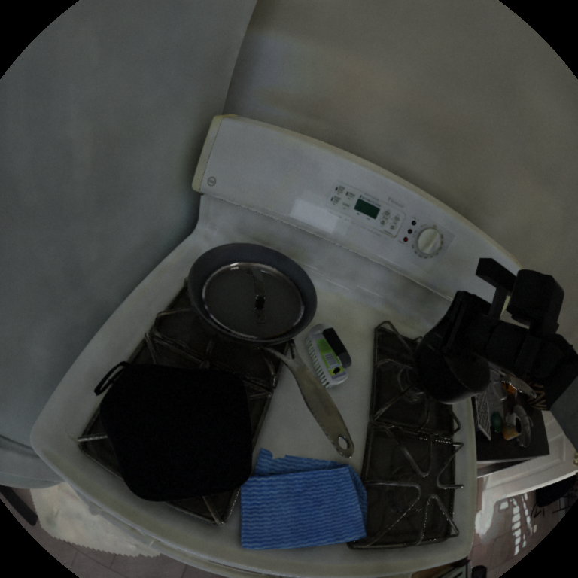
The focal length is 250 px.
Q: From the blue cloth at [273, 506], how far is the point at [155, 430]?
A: 0.180 metres.
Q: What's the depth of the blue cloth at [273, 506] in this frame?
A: 0.229 metres.
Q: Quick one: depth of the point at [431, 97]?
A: 0.393 metres.
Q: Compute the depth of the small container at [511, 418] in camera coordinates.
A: 0.551 metres.
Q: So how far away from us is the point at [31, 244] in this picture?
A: 0.163 metres.
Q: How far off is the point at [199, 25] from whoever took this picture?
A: 0.203 metres.
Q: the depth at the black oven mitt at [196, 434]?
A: 0.214 metres.
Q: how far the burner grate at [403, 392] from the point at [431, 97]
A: 0.657 metres.
